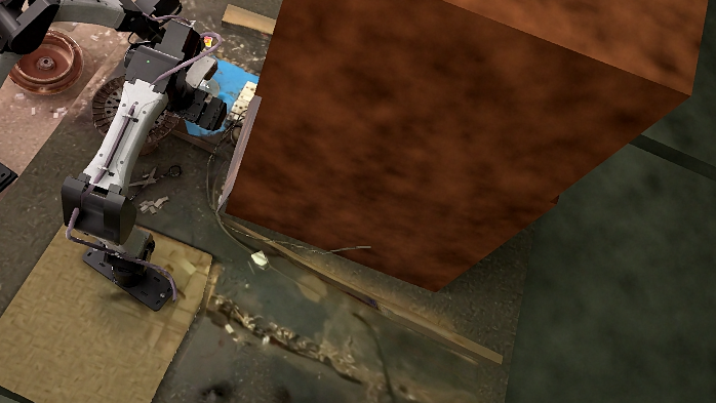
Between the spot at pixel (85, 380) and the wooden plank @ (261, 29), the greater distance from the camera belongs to the wooden plank @ (261, 29).
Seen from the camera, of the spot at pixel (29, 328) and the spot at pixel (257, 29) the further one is the spot at pixel (257, 29).
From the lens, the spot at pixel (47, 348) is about 124 centimetres away.
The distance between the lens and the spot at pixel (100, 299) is 131 centimetres.
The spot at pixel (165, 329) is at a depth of 131 centimetres.
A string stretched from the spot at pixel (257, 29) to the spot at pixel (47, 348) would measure 95 centimetres.
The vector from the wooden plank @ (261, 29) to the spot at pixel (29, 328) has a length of 94 centimetres.
